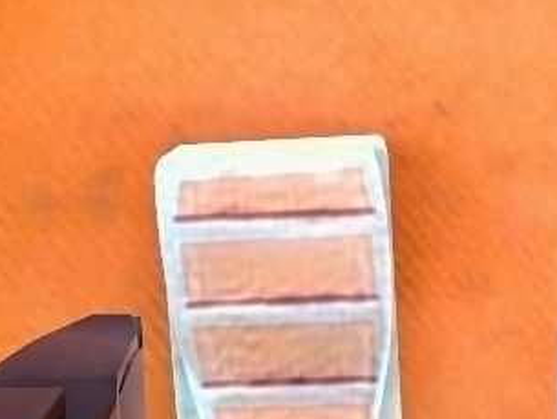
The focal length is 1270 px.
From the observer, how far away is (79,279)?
22.0cm

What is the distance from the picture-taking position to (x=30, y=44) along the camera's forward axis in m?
0.214

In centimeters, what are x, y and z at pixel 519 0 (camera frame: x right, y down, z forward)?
(4.0, -3.5, 20.8)

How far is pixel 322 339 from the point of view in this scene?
0.619 feet

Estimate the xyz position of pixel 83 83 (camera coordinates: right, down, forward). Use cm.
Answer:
(-3.2, -2.1, 21.5)

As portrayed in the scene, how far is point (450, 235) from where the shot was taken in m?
0.215

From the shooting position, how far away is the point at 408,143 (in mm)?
213

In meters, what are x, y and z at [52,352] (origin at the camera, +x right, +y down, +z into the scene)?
(-0.026, 0.017, 0.149)

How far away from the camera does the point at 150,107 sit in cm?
21.5

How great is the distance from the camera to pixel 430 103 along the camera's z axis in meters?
0.212

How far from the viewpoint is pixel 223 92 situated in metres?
0.213

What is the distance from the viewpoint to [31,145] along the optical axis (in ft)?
0.711
